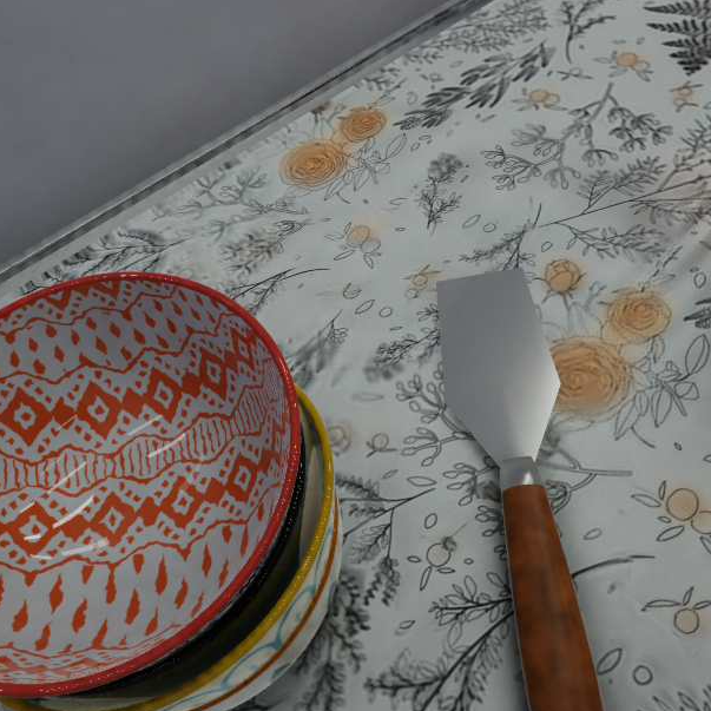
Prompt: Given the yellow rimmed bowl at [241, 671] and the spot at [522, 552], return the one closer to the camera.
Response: The yellow rimmed bowl at [241, 671]

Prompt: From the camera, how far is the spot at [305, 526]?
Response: 21.7 cm

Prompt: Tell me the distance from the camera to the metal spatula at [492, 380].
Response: 32.6 cm

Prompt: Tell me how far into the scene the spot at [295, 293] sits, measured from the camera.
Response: 38.2 cm

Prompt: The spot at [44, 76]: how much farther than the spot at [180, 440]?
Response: 14.2 cm

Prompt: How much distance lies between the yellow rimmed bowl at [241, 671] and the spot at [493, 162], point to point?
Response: 29.2 cm

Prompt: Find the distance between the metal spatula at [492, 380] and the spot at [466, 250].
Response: 8.0 cm

